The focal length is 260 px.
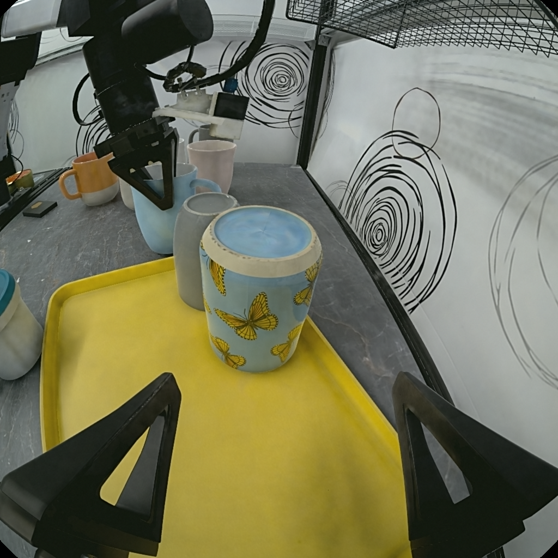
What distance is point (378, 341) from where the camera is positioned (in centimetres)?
26.2

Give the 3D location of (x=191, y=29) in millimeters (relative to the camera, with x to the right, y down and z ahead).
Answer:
(-66, -187, 127)

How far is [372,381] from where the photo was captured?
0.739 feet

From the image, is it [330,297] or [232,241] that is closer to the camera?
[232,241]

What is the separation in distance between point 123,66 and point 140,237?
0.248 m

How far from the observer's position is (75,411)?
15.5cm

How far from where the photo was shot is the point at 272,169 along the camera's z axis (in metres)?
0.630

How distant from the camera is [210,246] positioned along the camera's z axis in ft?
0.510

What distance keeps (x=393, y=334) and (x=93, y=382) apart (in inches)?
12.09

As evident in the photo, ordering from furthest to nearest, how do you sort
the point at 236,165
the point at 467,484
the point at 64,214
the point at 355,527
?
the point at 236,165 > the point at 64,214 > the point at 467,484 > the point at 355,527

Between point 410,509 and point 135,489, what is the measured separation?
0.346 feet

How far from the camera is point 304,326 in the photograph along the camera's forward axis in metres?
0.253

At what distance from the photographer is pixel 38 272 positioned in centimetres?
26.6

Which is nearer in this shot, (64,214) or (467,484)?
(467,484)

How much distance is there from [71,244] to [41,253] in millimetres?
57

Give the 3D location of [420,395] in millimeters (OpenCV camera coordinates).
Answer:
(49, 41, 77)

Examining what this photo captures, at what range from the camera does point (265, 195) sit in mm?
499
